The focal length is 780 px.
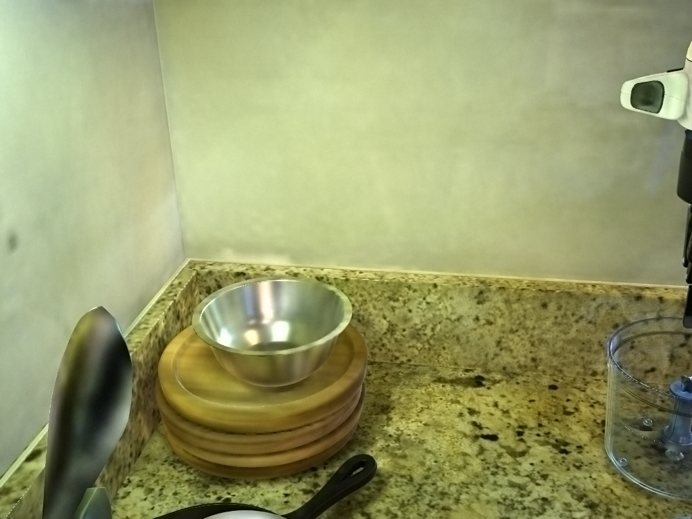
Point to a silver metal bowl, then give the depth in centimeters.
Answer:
(276, 327), 74.1 centimeters

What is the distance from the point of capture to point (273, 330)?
2.427ft

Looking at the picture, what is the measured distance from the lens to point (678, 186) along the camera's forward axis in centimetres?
58.2

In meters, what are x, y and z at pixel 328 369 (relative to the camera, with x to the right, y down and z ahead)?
(-0.016, 0.099, 0.700)

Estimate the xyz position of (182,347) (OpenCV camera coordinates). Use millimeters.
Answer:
(-155, 83, 736)

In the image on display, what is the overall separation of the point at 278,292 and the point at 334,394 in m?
0.129

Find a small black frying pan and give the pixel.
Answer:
[328,498]

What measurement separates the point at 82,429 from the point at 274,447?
30.1 centimetres

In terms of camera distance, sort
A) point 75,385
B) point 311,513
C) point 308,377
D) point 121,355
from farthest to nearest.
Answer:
1. point 308,377
2. point 311,513
3. point 121,355
4. point 75,385

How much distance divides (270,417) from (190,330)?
6.43 inches

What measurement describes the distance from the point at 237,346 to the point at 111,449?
35.0 cm

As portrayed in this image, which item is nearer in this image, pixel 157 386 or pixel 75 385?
pixel 75 385

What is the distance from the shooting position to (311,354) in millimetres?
644

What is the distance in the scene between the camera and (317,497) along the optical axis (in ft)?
2.014

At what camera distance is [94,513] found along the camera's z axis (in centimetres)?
34.4

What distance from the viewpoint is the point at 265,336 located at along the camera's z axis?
2.417ft

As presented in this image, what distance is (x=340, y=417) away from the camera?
674 millimetres

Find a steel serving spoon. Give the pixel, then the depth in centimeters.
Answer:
[83,446], 36.0 centimeters

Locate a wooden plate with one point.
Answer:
(330, 422)

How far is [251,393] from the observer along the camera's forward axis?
0.669 metres

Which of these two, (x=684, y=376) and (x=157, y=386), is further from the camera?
(x=157, y=386)
